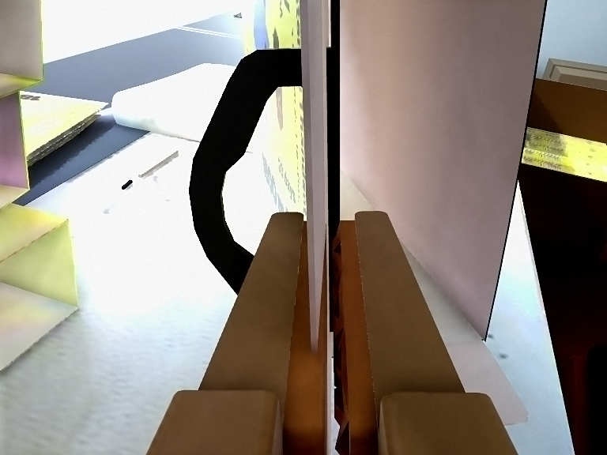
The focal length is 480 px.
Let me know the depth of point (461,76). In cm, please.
The camera is 13.3 centimeters from point (461,76).
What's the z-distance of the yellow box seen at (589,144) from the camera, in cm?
It's roughly 103.3 centimeters from the lens.
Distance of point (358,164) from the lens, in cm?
I'd say 23.4 centimeters.
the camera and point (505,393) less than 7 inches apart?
yep
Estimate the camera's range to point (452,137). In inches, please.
I'd say 5.6 inches.
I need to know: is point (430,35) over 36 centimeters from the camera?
nope
